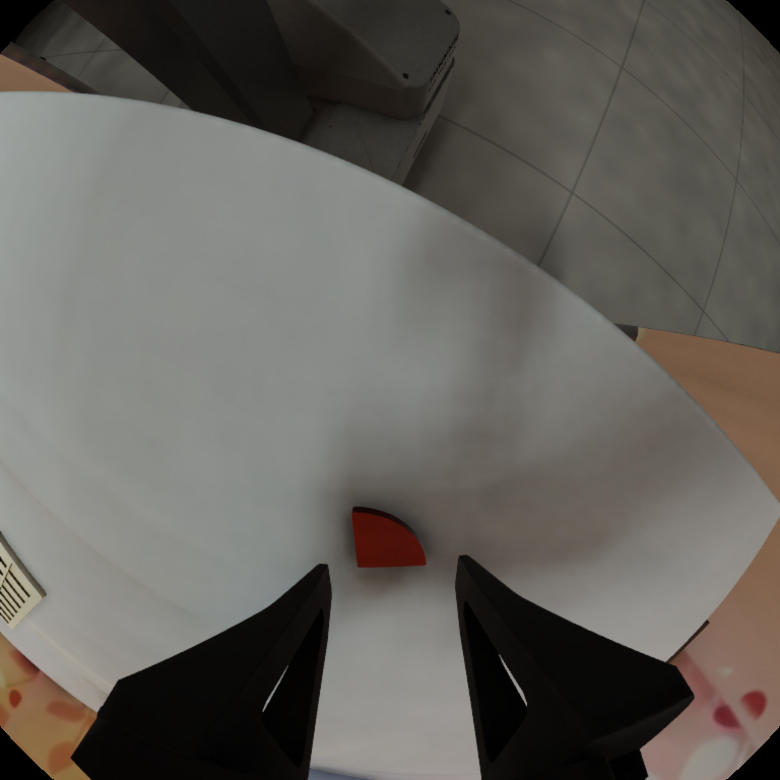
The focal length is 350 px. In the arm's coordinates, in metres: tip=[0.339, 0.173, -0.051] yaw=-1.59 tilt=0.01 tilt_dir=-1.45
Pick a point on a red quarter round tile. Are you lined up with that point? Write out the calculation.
Red quarter round tile: pixel (389, 546)
Spot straight below the gripper: (392, 549)
Gap right in the image ≈ -0.001 m
Gap up in the image ≈ 0.001 m
Image right, in the arm's axes = (cos(yaw), sin(yaw)) = (cos(-1.59), sin(-1.59)) = (-0.019, -1.000)
Image up, in the arm's axes = (-sin(yaw), cos(yaw)) = (1.000, -0.019)
Move = gap right × image right + gap up × image up = -0.001 × (-0.019, -1.000) + 0.001 × (1.000, -0.019) = (0.001, 0.001) m
Target = tip + move = (0.339, 0.173) + (0.001, 0.001) = (0.340, 0.174) m
Distance to move = √(0.001² + 0.001²) = 0.001 m
Lined up (within 0.02 m)? 0.001 < 0.02, so yes
